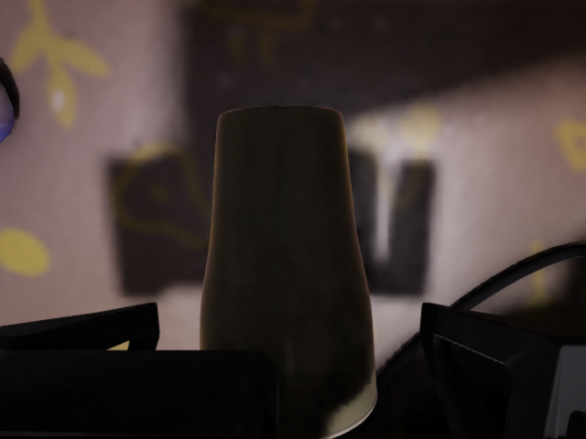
So which is further, point (x=176, y=165) or point (x=252, y=211)? point (x=176, y=165)
Along the optical axis, what's the offset from point (x=174, y=381) to point (x=579, y=191)? 128 mm
What's the z-distance of the cup seen at (x=311, y=267) from the camera? 147 mm
